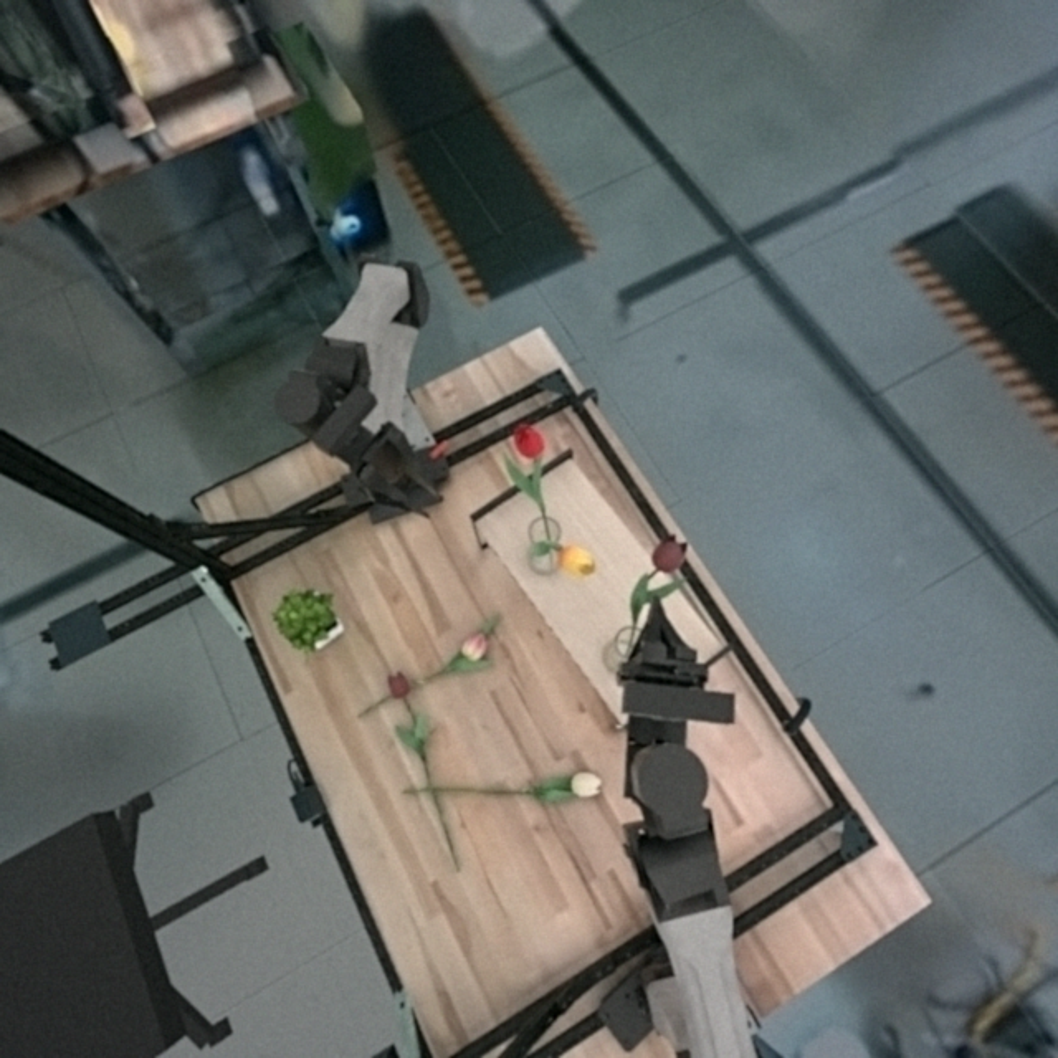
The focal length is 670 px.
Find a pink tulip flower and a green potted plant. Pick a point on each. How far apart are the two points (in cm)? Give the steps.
Pink tulip flower: pixel (476, 640), depth ≈ 115.8 cm
Green potted plant: pixel (309, 615), depth ≈ 105.5 cm
Gap in the image plane ≈ 26.1 cm
Depth gap = 115.8 - 105.5 = 10.3 cm
Distance = sqrt(gap in the image plane^2 + depth gap^2) = sqrt(26.1^2 + 10.3^2) = 28.1 cm
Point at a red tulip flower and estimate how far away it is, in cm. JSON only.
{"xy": [528, 448], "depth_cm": 81.3}
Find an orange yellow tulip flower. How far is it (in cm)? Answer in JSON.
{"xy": [574, 561], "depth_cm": 77.8}
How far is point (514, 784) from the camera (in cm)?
111.4
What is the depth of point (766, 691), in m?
1.132
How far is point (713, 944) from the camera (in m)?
0.573
